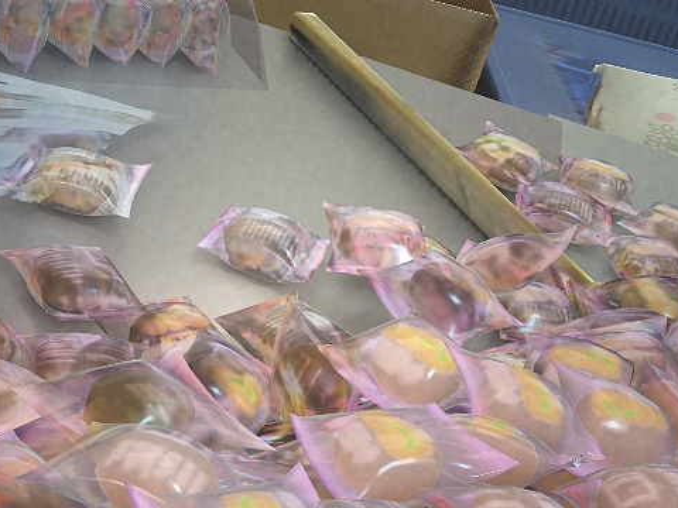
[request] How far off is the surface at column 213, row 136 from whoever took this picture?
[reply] 1.22 m
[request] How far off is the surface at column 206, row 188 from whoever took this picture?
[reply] 1.14 m
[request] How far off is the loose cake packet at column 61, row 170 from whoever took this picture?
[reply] 1.04 m
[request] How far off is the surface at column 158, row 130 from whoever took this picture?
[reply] 1.20 m
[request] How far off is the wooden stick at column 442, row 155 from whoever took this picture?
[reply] 1.25 m
